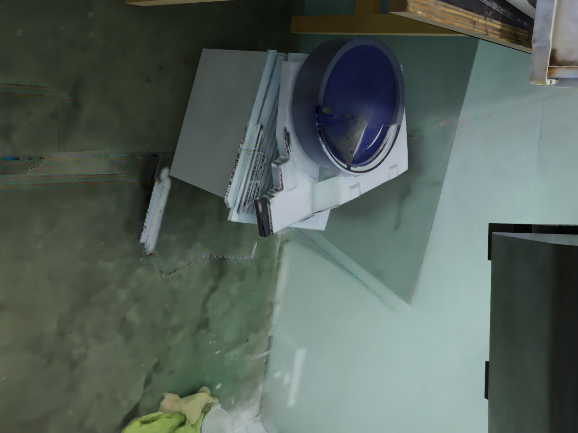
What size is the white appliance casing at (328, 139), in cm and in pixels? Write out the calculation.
Actual span ≈ 31.2 cm
Endpoints: (324, 41), (332, 208)
Span in the image = √((332 − 324)² + (208 − 41)²) = 167 px
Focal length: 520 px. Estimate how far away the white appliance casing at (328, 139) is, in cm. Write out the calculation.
Distance = focal length × actual span / span in the image = 520 × 31.2 / 167 = 97.1 cm
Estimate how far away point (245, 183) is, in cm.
100.0
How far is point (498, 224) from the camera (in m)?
0.070
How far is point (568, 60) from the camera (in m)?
0.627
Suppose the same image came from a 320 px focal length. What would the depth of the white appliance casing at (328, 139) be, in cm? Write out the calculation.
Distance = focal length × actual span / span in the image = 320 × 31.2 / 167 = 59.8 cm
